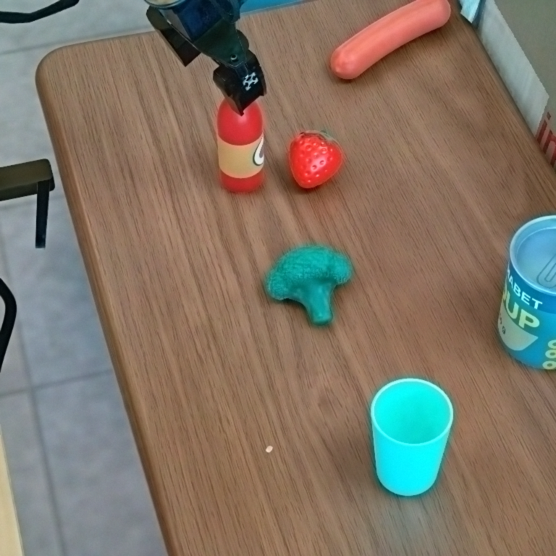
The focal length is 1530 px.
Prompt: Let me check the distance from the green broccoli @ [327, 268] to the turquoise cup @ [413, 448]. Give it in inches. Answer in JSON.
Response: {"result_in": 7.1}

Prompt: Of the two, the green broccoli @ [327, 268] and the turquoise cup @ [413, 448], which one is farther back? Answer in JSON.
Response: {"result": "green broccoli"}

Prompt: Is it more than 94 in from the camera to the red toy fruit @ [308, 148]? Answer in JSON.
Response: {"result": false}

